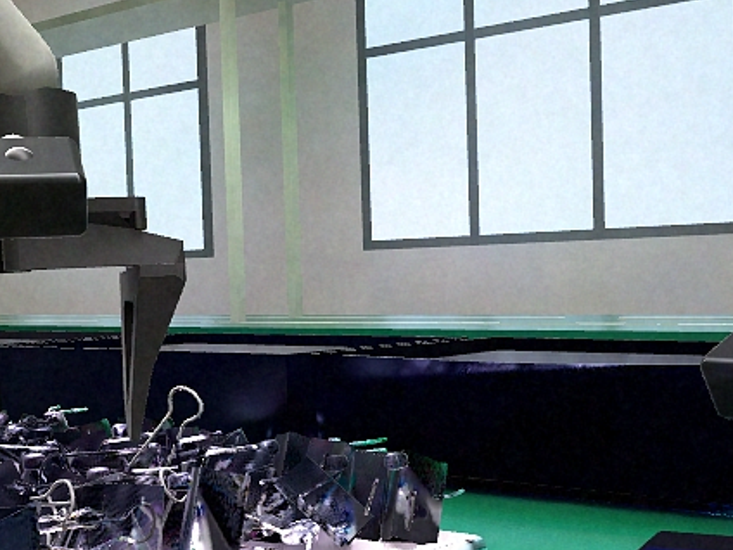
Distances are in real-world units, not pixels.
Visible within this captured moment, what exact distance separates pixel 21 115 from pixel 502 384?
55.9cm

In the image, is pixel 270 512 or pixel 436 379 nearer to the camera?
pixel 270 512

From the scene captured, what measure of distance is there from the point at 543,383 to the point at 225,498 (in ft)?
1.217

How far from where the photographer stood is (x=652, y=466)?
0.868 metres

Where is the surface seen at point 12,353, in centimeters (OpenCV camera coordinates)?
(-40.6, 9.0, 134.0)

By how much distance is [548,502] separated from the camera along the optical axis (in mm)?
900

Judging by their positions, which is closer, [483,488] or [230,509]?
[230,509]

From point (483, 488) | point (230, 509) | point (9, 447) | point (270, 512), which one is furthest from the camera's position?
point (483, 488)

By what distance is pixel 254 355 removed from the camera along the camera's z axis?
110.6cm

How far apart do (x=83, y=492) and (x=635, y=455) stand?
0.442 m

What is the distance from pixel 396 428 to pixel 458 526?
19.6cm

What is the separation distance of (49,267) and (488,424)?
21.87 inches

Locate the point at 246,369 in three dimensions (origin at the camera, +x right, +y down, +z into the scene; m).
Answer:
(-0.114, 0.089, 1.114)

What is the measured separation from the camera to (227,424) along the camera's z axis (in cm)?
113.5

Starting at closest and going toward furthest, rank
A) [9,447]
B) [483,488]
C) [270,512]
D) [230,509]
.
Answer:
[230,509], [270,512], [9,447], [483,488]

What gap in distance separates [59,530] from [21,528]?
0.072ft

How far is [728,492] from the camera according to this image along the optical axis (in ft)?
2.738

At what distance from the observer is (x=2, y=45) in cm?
45.4

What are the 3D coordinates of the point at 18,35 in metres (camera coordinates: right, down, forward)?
(-0.136, -0.093, 0.459)

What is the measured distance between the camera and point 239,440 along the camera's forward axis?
2.422ft

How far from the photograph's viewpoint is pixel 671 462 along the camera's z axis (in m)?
0.859

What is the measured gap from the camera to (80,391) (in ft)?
4.167
